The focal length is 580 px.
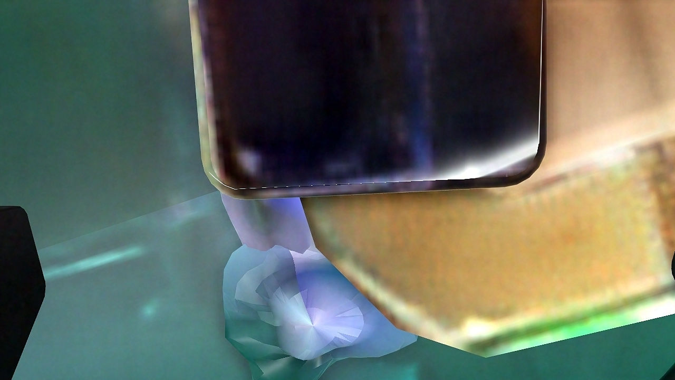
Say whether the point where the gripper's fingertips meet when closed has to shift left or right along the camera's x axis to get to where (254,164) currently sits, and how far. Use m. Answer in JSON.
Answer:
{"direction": "left", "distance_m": 0.019}

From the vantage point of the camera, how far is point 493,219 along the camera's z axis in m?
0.125

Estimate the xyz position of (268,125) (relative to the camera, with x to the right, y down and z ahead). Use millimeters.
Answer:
(-14, -13, 114)

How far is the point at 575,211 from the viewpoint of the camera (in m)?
0.125

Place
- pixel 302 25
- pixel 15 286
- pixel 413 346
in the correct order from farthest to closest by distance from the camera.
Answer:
pixel 413 346
pixel 302 25
pixel 15 286

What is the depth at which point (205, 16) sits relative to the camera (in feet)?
0.364

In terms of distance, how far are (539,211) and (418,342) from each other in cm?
9.8

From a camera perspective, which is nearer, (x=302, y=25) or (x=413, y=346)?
(x=302, y=25)

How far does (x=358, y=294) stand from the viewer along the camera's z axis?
169 millimetres

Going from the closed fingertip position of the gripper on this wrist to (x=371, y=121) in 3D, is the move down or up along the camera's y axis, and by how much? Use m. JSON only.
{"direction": "up", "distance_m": 0.020}

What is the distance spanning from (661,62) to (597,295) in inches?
2.04

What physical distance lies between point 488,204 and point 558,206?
0.015 m

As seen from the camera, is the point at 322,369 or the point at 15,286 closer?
the point at 15,286

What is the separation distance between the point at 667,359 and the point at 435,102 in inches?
6.32

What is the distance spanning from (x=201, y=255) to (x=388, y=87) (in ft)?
0.377

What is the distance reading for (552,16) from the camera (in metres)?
0.120

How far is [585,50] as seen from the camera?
4.75 inches

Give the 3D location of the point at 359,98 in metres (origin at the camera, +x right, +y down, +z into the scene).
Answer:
(0.004, -0.018, 0.114)

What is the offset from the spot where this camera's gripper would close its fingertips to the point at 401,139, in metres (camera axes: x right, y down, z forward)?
(0.010, -0.017, 0.035)

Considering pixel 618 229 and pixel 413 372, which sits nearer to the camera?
pixel 618 229

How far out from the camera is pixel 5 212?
0.073m

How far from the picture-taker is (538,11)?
112mm

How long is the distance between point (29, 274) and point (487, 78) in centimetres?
8.6

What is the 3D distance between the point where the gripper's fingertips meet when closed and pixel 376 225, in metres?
0.045

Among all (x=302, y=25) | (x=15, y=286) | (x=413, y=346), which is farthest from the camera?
(x=413, y=346)

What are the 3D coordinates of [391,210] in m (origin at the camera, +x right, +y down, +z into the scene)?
(0.012, 0.005, 0.125)

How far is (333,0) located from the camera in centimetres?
11.1
